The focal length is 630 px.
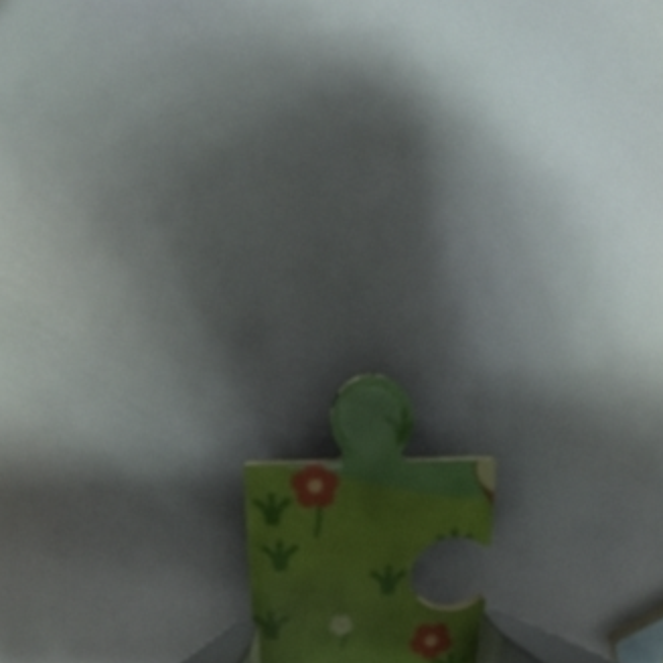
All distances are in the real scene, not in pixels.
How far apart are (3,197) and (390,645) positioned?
11.2 cm

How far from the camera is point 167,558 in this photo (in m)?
0.116

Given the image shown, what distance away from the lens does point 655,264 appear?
4.66 inches

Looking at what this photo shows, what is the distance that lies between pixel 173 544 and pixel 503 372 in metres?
0.073

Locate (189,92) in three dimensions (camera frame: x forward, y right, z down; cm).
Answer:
(11.3, -2.6, -4.6)

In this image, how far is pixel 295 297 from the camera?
4.55 inches

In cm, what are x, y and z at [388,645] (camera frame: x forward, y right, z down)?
(9.8, 1.0, 5.4)

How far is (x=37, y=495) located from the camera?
0.376ft

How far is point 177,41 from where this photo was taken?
0.369 ft

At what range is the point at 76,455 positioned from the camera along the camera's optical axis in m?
0.115

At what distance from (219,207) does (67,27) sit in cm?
5.1

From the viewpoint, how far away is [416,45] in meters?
0.115

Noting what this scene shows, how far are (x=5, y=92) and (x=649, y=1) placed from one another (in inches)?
5.34

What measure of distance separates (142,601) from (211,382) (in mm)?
48

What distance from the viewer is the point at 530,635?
0.085 metres

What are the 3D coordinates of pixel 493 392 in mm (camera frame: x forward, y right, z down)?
(118, 31, 11)

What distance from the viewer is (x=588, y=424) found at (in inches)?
4.68

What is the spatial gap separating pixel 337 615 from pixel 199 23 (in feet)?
0.369
